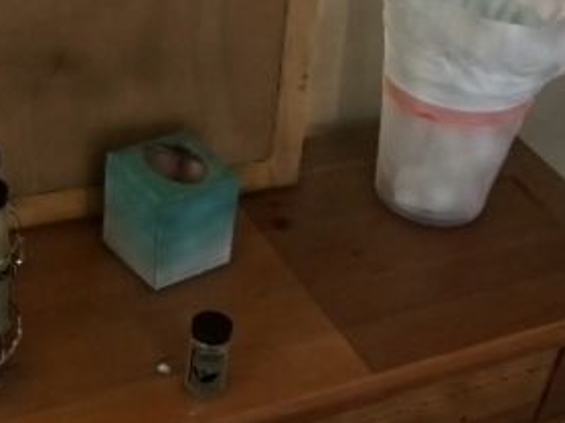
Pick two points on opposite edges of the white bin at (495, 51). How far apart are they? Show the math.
True size ≈ 21.3 cm
Endpoints: (383, 74), (548, 81)
Size in the image = √((548 − 383)² + (81 − 74)²) = 165 px
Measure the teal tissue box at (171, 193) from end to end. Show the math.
True size ≈ 18.6 cm
Endpoints: (167, 286), (175, 133)
Size in the image = √((175 − 167)² + (286 − 133)²) = 153 px
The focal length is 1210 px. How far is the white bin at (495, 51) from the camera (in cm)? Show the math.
Distance = focal length × true size / size in the image = 1210 × 21.3 / 165 = 156.2 cm
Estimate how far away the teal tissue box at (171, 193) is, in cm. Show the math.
Distance = focal length × true size / size in the image = 1210 × 18.6 / 153 = 147.1 cm
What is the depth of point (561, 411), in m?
1.829
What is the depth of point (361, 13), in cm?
172.2
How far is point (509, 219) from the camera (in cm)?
171.9
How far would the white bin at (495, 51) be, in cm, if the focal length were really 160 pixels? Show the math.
Distance = focal length × true size / size in the image = 160 × 21.3 / 165 = 20.7 cm
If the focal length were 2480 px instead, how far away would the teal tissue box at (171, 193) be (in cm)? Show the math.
Distance = focal length × true size / size in the image = 2480 × 18.6 / 153 = 301.5 cm
